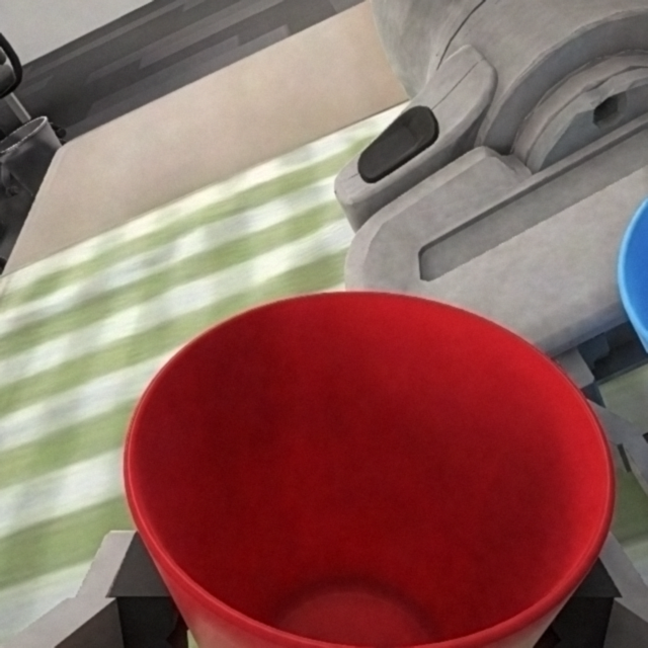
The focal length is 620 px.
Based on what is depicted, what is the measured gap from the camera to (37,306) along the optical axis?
521 mm

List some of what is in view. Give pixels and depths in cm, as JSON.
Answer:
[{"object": "red cup", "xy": [492, 466], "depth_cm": 11.5}]

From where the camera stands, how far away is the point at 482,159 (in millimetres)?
196

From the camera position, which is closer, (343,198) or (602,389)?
(343,198)

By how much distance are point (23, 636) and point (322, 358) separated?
65 mm

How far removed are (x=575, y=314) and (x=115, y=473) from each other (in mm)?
271

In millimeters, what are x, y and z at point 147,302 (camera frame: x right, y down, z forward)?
(-131, -16, 460)

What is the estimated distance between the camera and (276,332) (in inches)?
4.49

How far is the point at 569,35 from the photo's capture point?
0.18m

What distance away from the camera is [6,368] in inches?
18.49

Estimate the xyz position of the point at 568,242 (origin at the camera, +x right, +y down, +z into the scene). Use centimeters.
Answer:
(6.9, -2.3, 17.6)

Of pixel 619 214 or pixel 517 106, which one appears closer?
pixel 619 214

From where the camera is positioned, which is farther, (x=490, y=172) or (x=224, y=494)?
(x=490, y=172)

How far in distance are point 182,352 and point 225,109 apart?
2.105ft

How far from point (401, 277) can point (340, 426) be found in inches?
3.20

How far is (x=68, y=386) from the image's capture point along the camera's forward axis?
42.2 centimetres

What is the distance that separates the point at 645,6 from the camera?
0.18 metres

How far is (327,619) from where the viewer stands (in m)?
0.14
